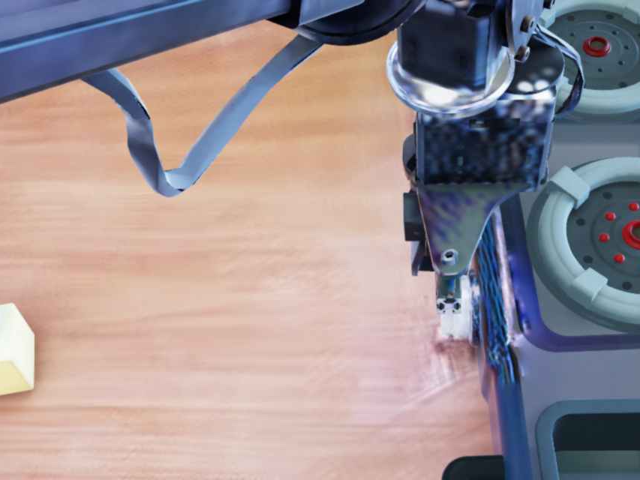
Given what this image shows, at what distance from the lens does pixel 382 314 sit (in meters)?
0.450

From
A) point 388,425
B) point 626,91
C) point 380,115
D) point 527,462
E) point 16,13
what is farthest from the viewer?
point 380,115

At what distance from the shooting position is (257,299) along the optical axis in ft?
1.508

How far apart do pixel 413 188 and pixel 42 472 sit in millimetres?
209

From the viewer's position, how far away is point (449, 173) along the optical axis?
12.99 inches

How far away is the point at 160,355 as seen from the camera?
1.466 ft

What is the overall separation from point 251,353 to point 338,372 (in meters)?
0.041

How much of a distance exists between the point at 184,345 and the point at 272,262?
60 millimetres

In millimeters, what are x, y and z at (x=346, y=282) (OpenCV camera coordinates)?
(13, 20, 461)

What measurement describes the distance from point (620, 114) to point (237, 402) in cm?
22.3

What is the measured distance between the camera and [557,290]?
0.402 m

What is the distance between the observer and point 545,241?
1.344 ft

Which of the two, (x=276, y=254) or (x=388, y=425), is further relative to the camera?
(x=276, y=254)

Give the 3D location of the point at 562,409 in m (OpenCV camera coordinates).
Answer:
(0.093, 0.065, 0.369)

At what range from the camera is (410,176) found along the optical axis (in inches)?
13.56

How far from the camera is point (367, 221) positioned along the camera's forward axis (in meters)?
0.481

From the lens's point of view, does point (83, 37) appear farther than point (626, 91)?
No

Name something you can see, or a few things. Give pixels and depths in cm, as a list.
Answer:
- yellow cube [16, 356]: 42.4 cm
